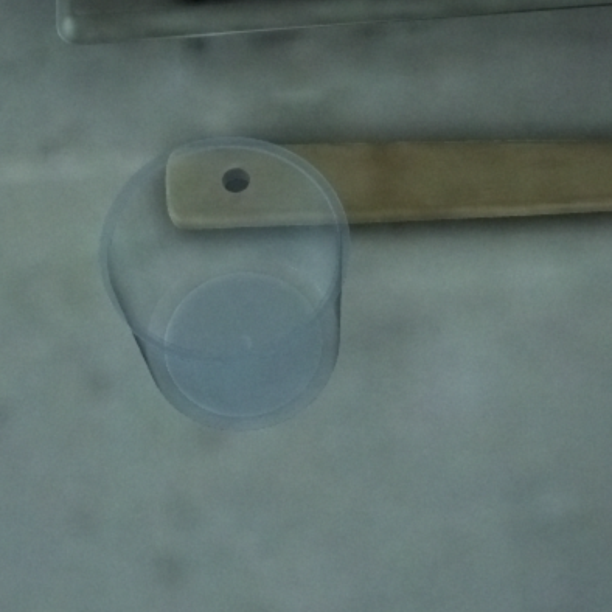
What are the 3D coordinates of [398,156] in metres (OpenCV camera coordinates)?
(0.027, -0.045, 0.937)

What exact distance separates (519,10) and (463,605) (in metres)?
0.192

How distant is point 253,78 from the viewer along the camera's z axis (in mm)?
960

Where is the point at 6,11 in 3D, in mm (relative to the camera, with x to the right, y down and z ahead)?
(-93, -91, 976)

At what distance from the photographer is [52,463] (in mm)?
910

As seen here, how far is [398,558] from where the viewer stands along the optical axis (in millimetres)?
891

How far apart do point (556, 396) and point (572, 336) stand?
0.020 meters

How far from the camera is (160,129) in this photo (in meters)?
0.954

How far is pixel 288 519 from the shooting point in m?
0.898

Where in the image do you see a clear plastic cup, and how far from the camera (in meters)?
(179, 258), 0.922 meters

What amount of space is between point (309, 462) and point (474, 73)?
13.5cm

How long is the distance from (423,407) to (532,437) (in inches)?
1.28

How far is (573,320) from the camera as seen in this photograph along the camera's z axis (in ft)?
3.014

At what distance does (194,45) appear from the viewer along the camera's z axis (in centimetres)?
96.6

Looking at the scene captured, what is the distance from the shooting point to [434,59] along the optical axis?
3.144ft

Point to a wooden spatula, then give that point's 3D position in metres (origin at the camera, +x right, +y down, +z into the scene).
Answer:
[570, 173], at (0.078, -0.039, 0.930)
